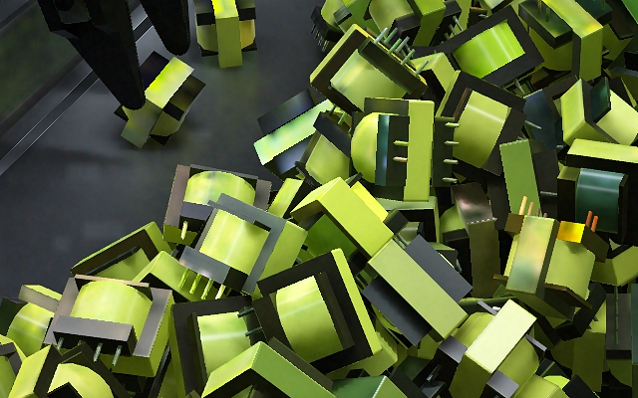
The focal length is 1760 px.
estimated 3D distance, the spot at (31, 257) to the loose component at (264, 237): 12.9 centimetres
Euclidean distance the spot at (9, 167) to the spot at (328, 104): 11.8 centimetres
camera proximity the spot at (388, 138) vs the spot at (9, 167): the spot at (388, 138)
the spot at (328, 104) minus the loose component at (264, 237) depth: 8.4 centimetres
measured depth of the spot at (624, 325): 41.8 centimetres
